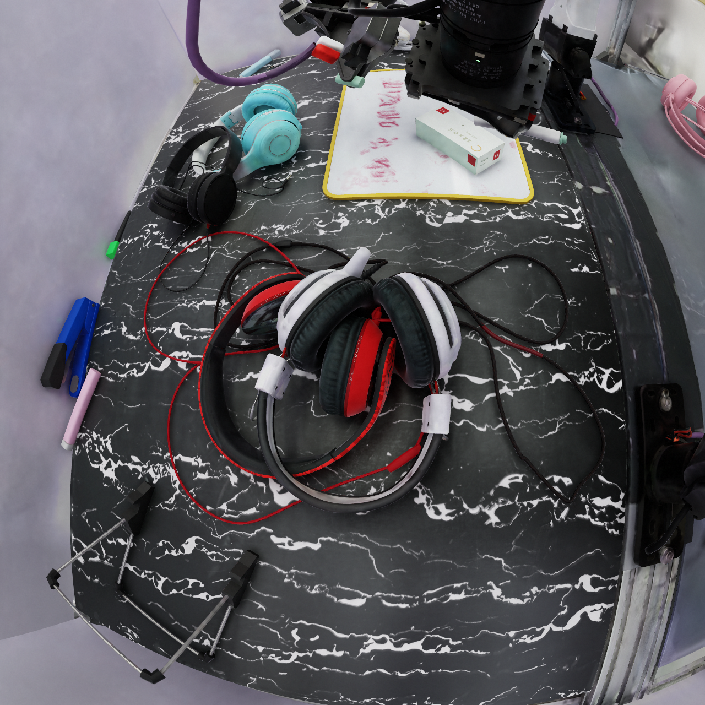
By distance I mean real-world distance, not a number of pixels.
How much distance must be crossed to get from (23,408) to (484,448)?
1.846ft

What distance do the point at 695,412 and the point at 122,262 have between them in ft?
2.69

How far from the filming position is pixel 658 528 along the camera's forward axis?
0.783 feet

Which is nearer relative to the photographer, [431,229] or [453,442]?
[453,442]

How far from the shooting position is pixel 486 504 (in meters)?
0.29

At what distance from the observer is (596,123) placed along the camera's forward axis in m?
0.41

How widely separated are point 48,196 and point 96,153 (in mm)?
138

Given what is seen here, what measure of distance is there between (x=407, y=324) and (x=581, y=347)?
0.702 ft

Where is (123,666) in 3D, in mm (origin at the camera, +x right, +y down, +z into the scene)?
(-307, 420, 264)

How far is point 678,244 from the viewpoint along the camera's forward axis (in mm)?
331

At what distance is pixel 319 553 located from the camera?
30.4 cm

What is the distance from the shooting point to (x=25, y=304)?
32.6cm

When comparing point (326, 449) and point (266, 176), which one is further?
point (266, 176)

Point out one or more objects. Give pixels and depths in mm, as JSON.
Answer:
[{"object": "headphone cable", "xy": [499, 339], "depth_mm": 335}, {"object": "pink stick", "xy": [83, 398], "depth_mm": 385}, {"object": "small wire easel", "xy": [132, 518], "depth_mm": 317}]

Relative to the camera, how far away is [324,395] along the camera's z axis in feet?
0.90

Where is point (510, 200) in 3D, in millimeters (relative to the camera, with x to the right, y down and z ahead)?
(196, -188, 379)

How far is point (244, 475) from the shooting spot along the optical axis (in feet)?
1.11

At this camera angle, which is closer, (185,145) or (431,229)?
(431,229)
